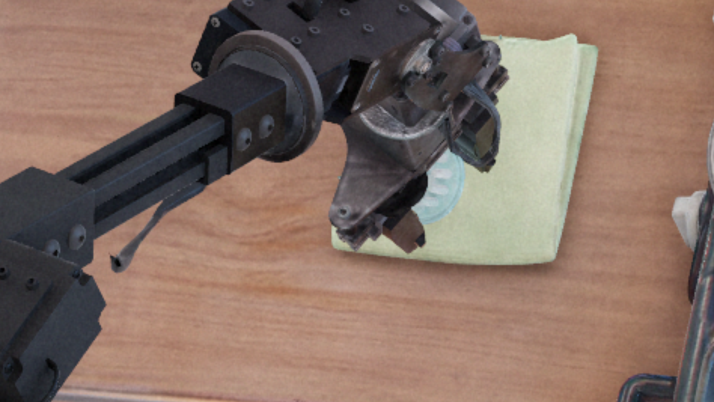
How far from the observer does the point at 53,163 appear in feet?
5.58

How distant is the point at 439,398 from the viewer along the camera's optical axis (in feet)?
5.17

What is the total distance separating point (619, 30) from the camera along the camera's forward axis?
1.62m

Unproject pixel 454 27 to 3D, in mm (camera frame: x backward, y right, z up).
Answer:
(-1444, 38, 68)

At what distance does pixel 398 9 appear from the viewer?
1.40 meters

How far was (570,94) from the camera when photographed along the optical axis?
1603mm

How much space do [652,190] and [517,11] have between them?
11.6cm

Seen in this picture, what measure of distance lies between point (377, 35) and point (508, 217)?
225 mm

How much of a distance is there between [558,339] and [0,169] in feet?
0.98

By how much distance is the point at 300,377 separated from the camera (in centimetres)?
160.5

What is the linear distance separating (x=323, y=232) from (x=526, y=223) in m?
0.10

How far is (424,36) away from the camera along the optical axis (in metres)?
1.40

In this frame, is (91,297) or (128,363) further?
(128,363)

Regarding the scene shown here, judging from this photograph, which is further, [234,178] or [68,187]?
[234,178]

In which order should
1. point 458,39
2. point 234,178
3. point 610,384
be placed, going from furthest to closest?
point 234,178 → point 610,384 → point 458,39

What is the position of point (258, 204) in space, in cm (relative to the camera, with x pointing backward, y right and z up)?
(-165.0, -4.4, -0.1)

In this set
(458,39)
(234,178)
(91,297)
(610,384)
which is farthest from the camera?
(234,178)

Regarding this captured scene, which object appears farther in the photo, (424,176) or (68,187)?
(424,176)

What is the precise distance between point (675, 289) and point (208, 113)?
304 mm

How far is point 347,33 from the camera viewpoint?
1378 mm

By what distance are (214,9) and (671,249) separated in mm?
267

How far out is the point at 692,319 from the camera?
149.6 cm

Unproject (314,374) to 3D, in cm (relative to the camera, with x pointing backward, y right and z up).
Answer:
(-160.3, -1.9, -7.5)
